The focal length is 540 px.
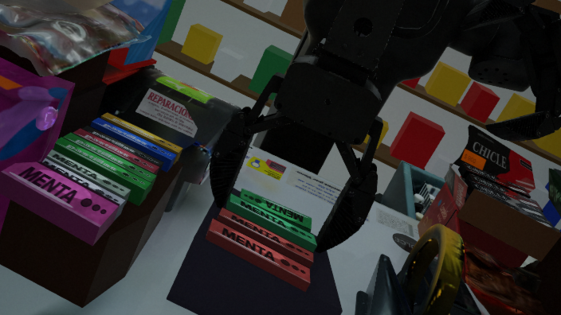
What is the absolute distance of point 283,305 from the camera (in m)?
0.44

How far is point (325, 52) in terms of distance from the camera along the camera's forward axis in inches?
16.99

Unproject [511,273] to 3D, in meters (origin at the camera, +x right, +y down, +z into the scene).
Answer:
(0.260, 0.131, 0.617)

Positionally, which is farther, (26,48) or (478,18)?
(478,18)

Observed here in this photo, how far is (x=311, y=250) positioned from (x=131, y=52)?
0.26 metres

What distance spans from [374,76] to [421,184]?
30.04 inches

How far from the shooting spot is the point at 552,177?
61.7 cm

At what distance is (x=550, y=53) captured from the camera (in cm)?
64.2

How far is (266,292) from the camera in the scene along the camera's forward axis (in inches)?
17.42

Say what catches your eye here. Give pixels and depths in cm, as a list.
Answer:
- dark tape dispenser (393, 303): 43.3 cm
- dark gum pack (497, 194): 68.1 cm
- gum display box (487, 152): 77.2 cm
- candy pack (74, 213): 36.5 cm

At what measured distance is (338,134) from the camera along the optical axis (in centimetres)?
44.0

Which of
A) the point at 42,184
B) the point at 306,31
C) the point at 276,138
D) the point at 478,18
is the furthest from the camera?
the point at 276,138

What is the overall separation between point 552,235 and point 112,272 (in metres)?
0.47

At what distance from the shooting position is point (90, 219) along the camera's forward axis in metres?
0.37

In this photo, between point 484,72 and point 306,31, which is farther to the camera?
point 306,31

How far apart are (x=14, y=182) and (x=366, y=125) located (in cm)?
26.3

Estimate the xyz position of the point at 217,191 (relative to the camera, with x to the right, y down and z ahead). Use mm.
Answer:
(-57, 30, 485)

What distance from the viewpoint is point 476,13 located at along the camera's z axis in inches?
22.94
